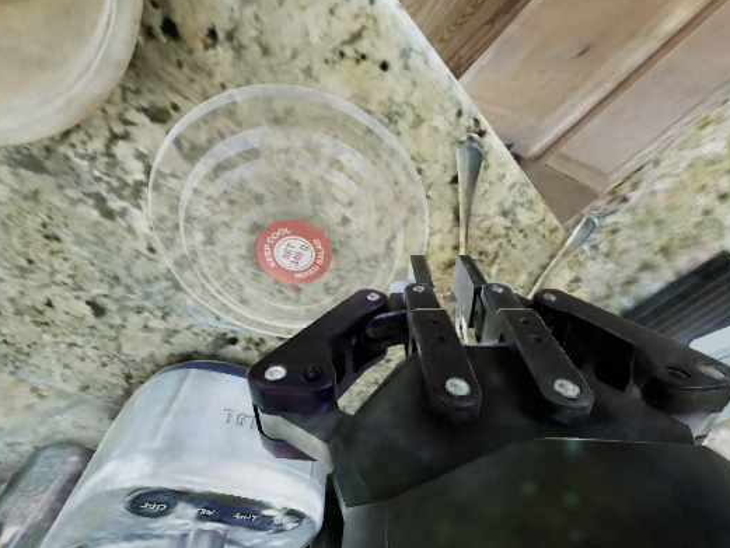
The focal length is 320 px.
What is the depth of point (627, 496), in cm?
3.5
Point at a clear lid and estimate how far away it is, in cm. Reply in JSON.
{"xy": [276, 227], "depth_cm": 21.9}
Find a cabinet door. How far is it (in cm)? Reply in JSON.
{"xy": [587, 13], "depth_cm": 59.3}
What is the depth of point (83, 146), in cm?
21.4
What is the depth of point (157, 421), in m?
0.260
